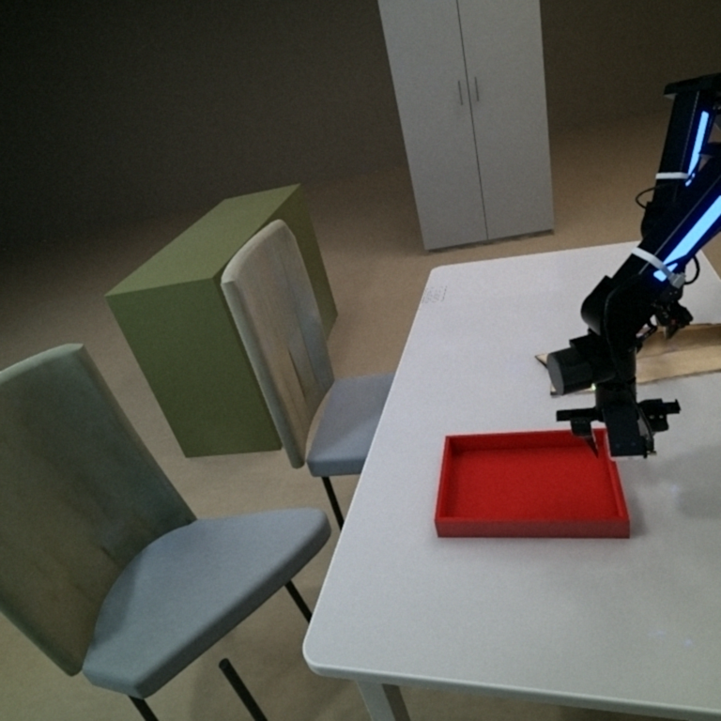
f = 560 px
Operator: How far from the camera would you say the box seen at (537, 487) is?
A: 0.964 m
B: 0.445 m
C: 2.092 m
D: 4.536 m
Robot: A
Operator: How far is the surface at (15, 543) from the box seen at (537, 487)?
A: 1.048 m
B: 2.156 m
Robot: A
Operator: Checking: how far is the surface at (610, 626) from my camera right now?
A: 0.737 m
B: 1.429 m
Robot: A
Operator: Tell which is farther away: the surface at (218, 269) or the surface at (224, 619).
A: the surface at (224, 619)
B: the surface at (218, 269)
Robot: B
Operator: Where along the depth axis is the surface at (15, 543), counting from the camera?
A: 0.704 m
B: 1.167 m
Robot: B
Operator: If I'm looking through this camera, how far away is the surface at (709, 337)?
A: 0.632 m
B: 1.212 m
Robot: B
